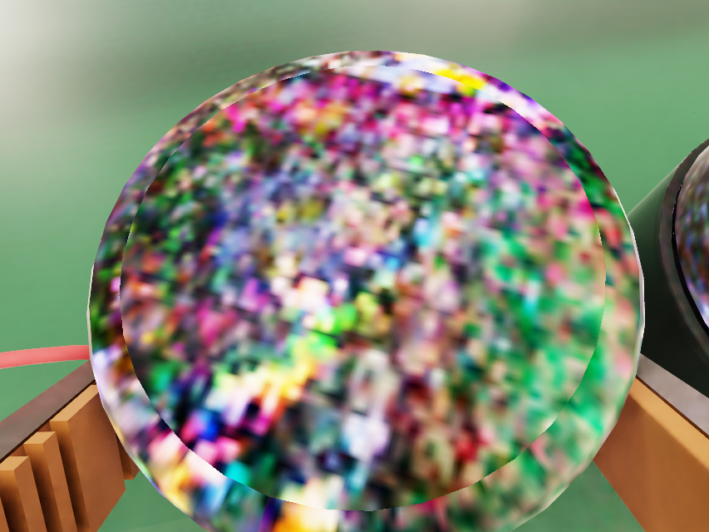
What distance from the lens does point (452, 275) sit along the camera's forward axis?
0.187 ft

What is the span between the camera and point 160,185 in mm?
66

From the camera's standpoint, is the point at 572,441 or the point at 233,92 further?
the point at 233,92

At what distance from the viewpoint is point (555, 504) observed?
0.476 feet

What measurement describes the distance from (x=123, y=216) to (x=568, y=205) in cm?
6.1

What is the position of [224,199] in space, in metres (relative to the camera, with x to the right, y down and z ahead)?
(-0.018, -0.009, 0.064)

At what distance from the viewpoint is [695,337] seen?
78 mm

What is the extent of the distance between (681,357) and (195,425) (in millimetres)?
85

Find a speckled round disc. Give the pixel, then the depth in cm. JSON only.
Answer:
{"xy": [415, 302], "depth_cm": 5.6}

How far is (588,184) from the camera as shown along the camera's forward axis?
0.06 m

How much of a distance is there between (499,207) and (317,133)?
0.094 ft

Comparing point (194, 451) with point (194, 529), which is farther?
point (194, 529)

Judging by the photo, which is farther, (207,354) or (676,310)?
(676,310)

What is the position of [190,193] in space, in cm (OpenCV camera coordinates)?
(-2.3, -1.0, 6.5)

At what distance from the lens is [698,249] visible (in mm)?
78

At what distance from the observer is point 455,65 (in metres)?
0.07

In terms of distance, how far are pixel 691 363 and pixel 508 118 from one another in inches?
2.26

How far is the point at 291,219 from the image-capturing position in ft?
0.20
